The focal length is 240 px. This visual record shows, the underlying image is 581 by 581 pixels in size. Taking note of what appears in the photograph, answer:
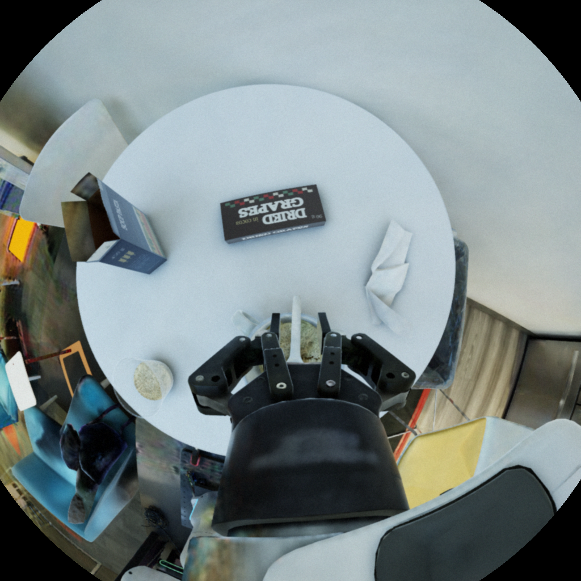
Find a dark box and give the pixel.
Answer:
(298, 212)

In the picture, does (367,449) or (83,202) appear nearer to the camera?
(367,449)

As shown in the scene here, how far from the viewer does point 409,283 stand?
0.357m

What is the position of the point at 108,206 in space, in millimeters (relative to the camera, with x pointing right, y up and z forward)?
(-233, 107, 231)

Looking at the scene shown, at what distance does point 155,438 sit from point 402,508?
0.686 meters

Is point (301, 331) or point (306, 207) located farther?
point (306, 207)

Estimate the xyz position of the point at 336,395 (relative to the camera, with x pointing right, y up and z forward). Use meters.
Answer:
(0.024, -0.055, 0.115)

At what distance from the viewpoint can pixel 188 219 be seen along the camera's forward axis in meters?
0.367

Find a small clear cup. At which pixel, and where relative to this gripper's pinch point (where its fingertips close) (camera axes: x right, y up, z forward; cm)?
[122,378], offset (-27.0, -10.8, 7.2)

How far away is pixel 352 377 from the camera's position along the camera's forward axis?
0.426 ft

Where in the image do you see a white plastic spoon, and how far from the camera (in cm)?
[296, 303], 25.3 cm

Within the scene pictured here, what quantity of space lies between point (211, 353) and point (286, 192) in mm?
276

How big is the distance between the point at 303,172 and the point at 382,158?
6.23 inches

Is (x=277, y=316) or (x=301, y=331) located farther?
(x=301, y=331)

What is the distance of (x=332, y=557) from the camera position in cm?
2.4

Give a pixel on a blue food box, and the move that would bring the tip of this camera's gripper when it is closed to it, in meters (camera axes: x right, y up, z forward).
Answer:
(113, 238), offset (-0.278, 0.109, 0.069)

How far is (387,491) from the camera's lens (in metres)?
0.050

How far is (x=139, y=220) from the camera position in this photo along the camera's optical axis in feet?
1.058

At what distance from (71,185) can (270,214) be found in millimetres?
835

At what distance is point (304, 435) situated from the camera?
0.068 meters

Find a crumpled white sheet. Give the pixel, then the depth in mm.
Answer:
(380,297), 353 mm

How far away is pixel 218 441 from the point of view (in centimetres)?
33.5
